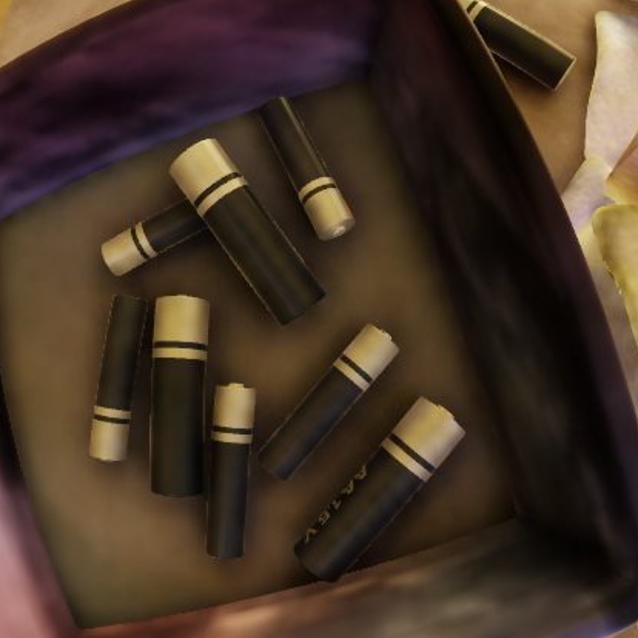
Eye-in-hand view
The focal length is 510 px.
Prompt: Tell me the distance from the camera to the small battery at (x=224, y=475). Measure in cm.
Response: 11.8 cm.

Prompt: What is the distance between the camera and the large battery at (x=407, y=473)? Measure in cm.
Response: 11.0 cm.

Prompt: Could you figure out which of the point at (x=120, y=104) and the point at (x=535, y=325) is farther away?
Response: The point at (x=120, y=104).

